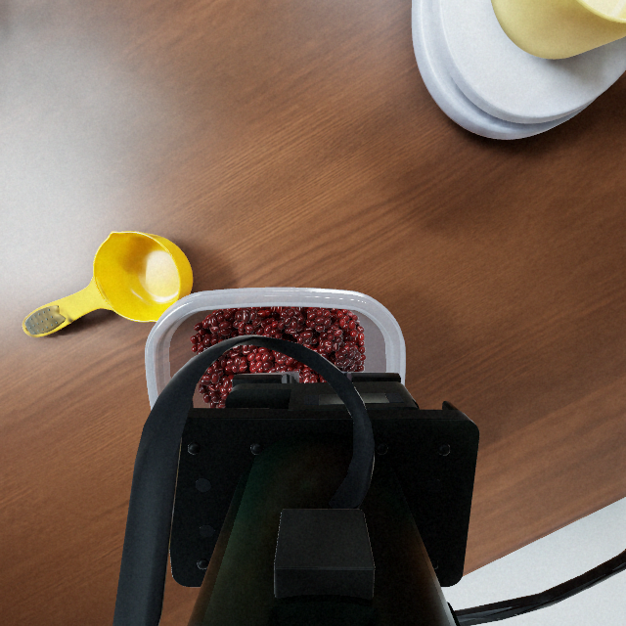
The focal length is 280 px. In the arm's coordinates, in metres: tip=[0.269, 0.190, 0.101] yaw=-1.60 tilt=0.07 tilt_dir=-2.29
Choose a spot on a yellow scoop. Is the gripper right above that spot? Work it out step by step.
Yellow scoop: pixel (130, 285)
Spot straight below the gripper: (315, 367)
Gap right in the image ≈ -0.149 m
Gap up in the image ≈ 0.061 m
Image right, in the arm's axes = (cos(yaw), sin(yaw)) = (cos(-1.60), sin(-1.60)) = (-0.029, -1.000)
Image up, in the arm's axes = (-sin(yaw), cos(yaw)) = (1.000, -0.029)
Move = gap right × image right + gap up × image up = -0.149 × (-0.029, -1.000) + 0.061 × (1.000, -0.029) = (0.065, 0.147) m
New position = tip + move = (0.269, 0.190) + (0.065, 0.147) = (0.334, 0.337) m
Length of the move = √(0.065² + 0.147²) = 0.161 m
Lined up (within 0.02 m)? 0.161 ≥ 0.02, so no
